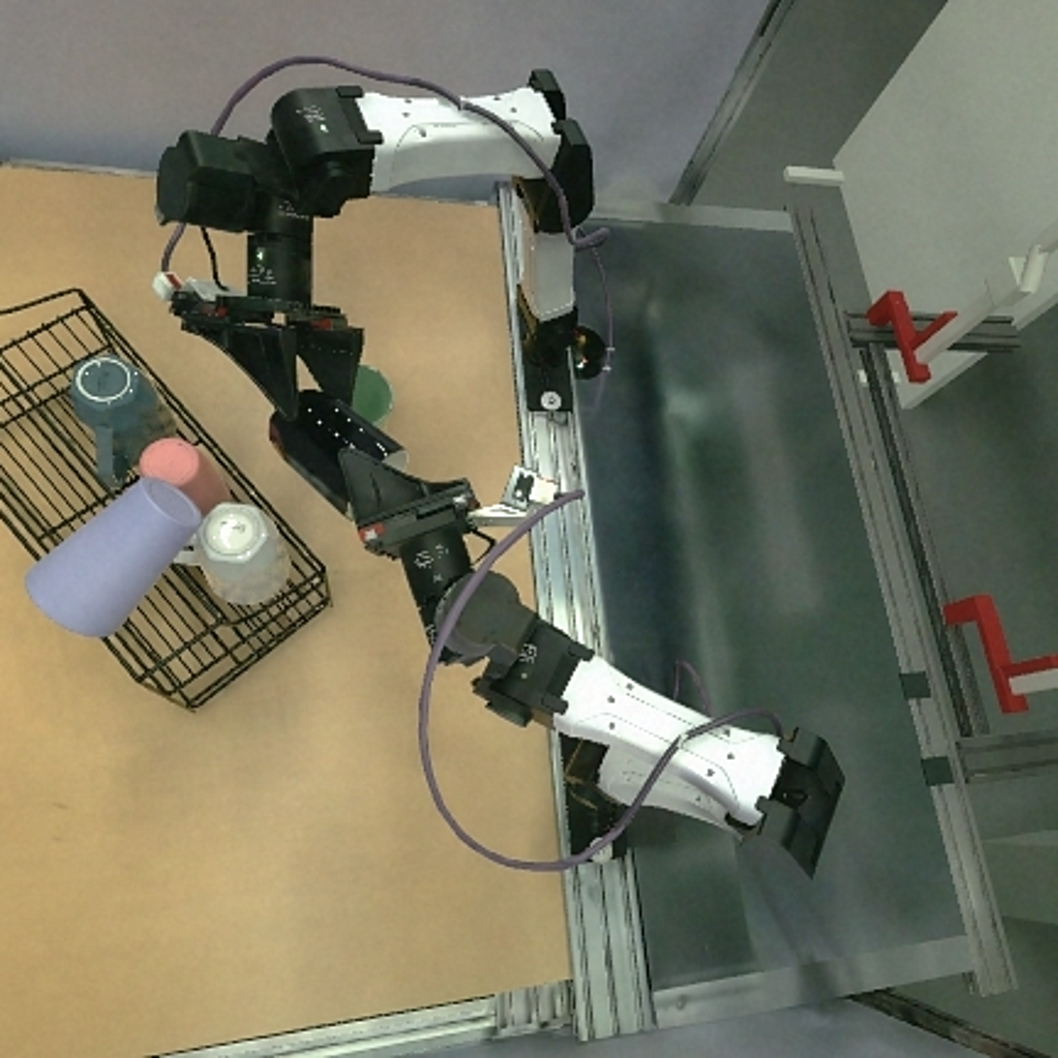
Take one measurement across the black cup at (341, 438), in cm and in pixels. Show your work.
True size ≈ 7.7 cm
Opposite edges: (304, 478), (362, 416)
Size in the image = √((362 − 304)² + (478 − 416)²) = 85 px
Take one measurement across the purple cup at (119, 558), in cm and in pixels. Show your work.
True size ≈ 7.5 cm
Opposite edges: (84, 524), (150, 589)
Size in the image = √((150 − 84)² + (589 − 524)²) = 93 px
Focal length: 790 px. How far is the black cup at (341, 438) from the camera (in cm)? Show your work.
Distance from the camera = focal length × true size ÷ size in the image = 790 × 7.7 ÷ 85 = 71.6 cm
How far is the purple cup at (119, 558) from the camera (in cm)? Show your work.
Distance from the camera = focal length × true size ÷ size in the image = 790 × 7.5 ÷ 93 = 63.7 cm
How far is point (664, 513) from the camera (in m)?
1.148
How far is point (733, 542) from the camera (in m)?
1.159
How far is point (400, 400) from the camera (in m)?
1.108
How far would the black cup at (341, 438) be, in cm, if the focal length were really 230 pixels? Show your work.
Distance from the camera = focal length × true size ÷ size in the image = 230 × 7.7 ÷ 85 = 20.8 cm
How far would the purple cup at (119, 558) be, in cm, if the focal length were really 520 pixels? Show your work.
Distance from the camera = focal length × true size ÷ size in the image = 520 × 7.5 ÷ 93 = 41.9 cm
